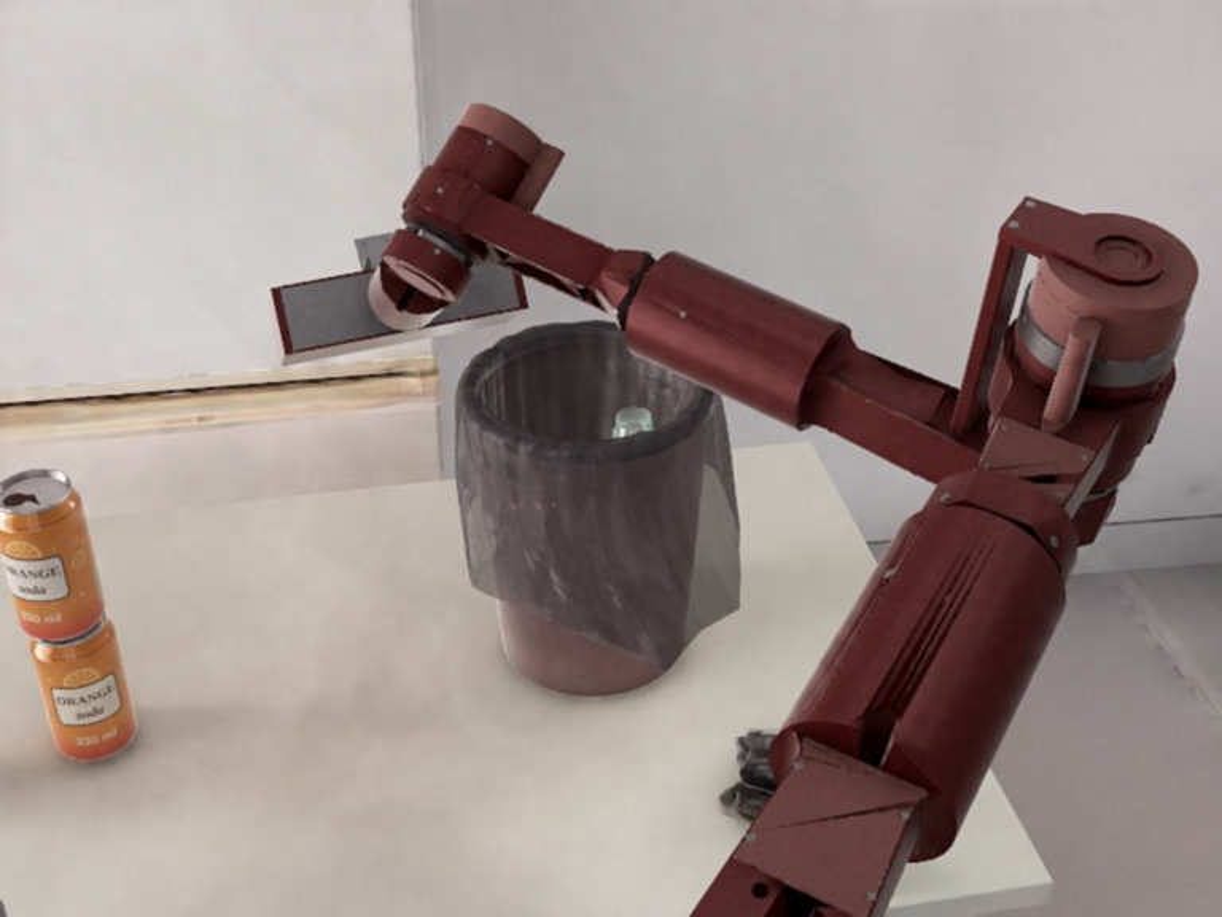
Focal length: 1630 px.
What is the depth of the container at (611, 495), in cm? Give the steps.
Actual span: about 21.1 cm
Edges: (459, 508), (735, 486)
Span in the image = sqrt((735 - 459)^2 + (508 - 486)^2) = 277 px
Depth = focal length * actual span / span in the image = 1630 * 21.1 / 277 = 124.2 cm
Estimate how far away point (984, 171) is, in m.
2.31
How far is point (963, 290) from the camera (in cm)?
241.2
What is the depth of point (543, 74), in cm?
216.0
